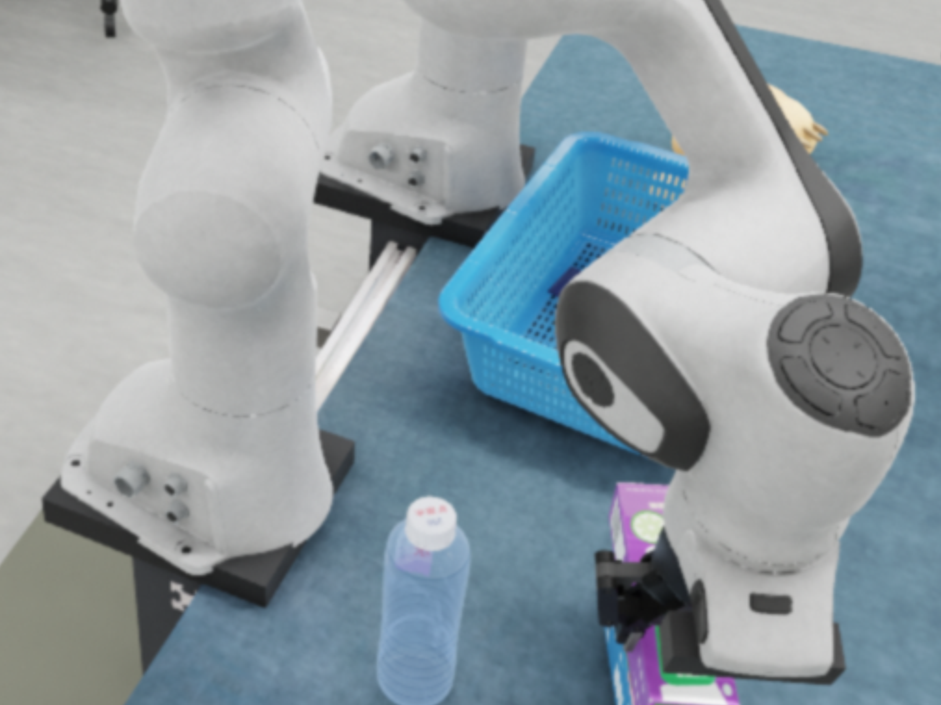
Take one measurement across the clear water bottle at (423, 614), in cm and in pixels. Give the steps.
True size ≈ 5.3 cm
Endpoints: (382, 612), (459, 617)
Apparent size = √((459 − 382)² + (617 − 612)²) = 77 px
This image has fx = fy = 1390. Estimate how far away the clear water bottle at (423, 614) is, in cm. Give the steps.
Depth = focal length × true size / apparent size = 1390 × 5.3 / 77 = 95.7 cm
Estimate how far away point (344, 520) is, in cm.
114.5
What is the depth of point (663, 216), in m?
0.744
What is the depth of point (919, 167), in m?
1.573
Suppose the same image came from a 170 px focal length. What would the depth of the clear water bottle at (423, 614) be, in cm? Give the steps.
Depth = focal length × true size / apparent size = 170 × 5.3 / 77 = 11.7 cm
